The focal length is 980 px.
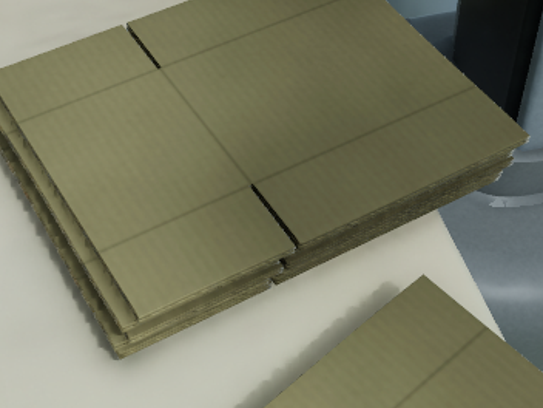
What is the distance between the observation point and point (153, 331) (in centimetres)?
52.8

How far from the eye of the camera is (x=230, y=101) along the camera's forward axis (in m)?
0.615

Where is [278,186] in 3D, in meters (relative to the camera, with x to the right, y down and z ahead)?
(0.004, -0.010, 0.575)

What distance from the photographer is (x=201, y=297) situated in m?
0.538

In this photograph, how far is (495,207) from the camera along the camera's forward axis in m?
1.264

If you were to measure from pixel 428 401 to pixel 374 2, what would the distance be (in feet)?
0.974

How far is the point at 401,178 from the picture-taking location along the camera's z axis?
58.7 centimetres

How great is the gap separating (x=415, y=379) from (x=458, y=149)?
6.16 inches

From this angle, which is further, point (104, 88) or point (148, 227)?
point (104, 88)

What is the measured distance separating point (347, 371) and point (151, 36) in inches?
10.47

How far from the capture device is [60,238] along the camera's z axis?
0.565 meters

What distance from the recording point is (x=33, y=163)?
0.581 metres

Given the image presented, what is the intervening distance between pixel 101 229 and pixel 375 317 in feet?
0.524

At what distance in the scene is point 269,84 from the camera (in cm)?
62.7

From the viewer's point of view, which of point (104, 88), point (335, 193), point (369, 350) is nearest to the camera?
point (369, 350)

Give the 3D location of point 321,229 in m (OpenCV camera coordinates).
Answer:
(0.028, 0.014, 0.558)

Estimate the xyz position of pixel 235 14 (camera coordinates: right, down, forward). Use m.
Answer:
(-0.025, -0.129, 0.667)

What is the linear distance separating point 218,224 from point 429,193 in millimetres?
135

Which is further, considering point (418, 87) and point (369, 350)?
point (418, 87)

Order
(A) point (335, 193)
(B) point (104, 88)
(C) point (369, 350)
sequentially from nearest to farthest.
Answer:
1. (C) point (369, 350)
2. (A) point (335, 193)
3. (B) point (104, 88)

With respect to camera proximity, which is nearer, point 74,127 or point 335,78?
point 74,127

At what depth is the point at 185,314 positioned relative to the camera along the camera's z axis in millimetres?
534

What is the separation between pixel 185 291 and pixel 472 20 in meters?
0.807
